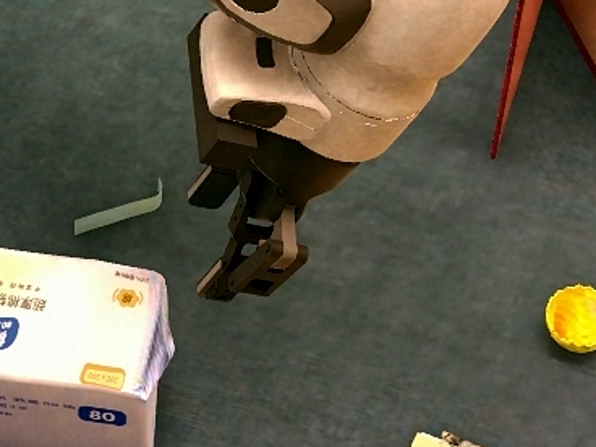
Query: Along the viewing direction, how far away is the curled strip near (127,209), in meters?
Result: 2.11
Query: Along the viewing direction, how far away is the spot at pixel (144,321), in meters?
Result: 1.97
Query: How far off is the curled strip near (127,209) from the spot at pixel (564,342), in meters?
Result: 0.31
